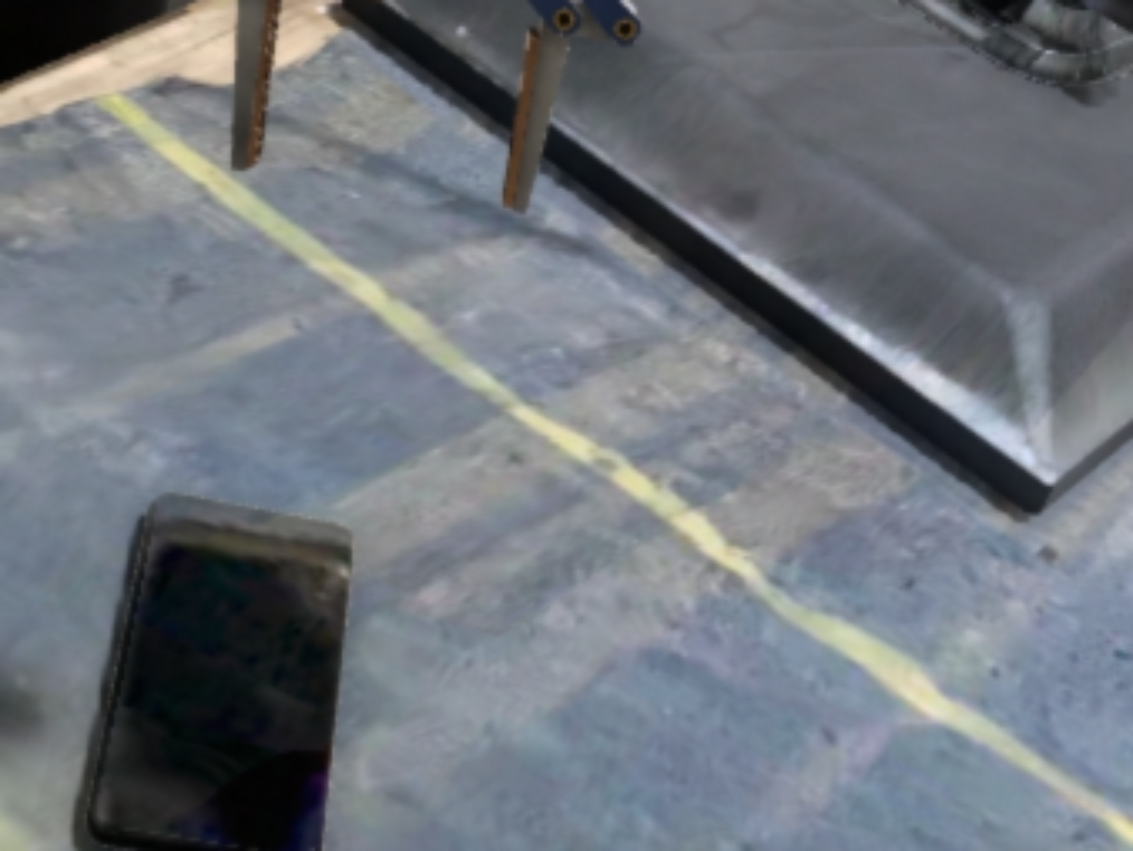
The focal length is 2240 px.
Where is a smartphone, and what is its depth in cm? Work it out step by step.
Position in the image: (232, 785)
Edge pixels: (118, 664), (337, 706)
Span in the image = √((337 − 118)² + (706 − 664)²) = 223 px
Actual span ≈ 7.7 cm
Distance from the camera = focal length × actual span / span in the image = 2240 × 7.7 / 223 = 77.3 cm
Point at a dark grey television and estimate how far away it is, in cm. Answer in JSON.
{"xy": [910, 1], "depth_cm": 116.5}
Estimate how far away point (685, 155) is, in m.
1.046
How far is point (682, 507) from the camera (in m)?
0.907
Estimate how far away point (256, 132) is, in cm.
68.4
